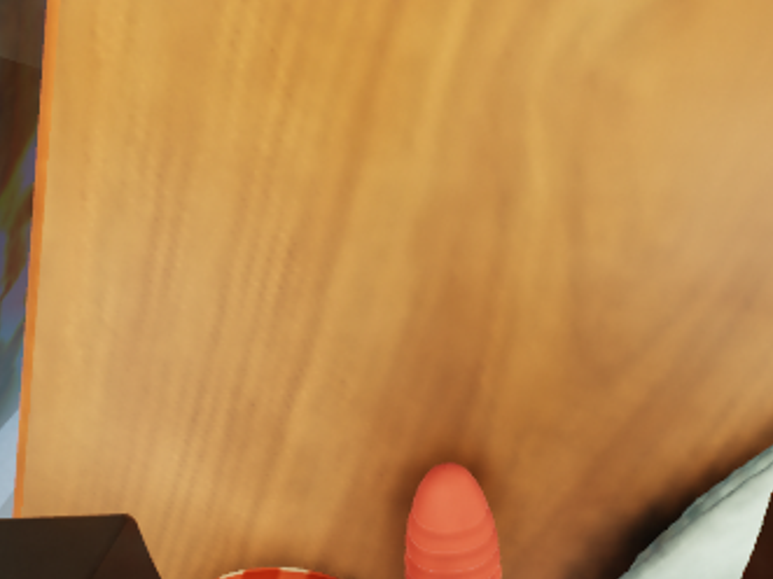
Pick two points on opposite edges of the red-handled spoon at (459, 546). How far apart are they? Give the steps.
Physical size ≈ 2.1 cm
Edges: (406, 550), (497, 544)
Size in the image = √((497 − 406)² + (550 − 544)²) = 91 px
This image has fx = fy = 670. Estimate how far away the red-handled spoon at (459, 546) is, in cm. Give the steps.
Distance from the camera = focal length × physical size / size in the image = 670 × 2.1 / 91 = 15.5 cm
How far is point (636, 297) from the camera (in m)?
0.139
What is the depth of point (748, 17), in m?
0.116
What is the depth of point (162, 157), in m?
0.130
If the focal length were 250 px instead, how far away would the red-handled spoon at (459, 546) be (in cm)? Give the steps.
Distance from the camera = focal length × physical size / size in the image = 250 × 2.1 / 91 = 5.8 cm
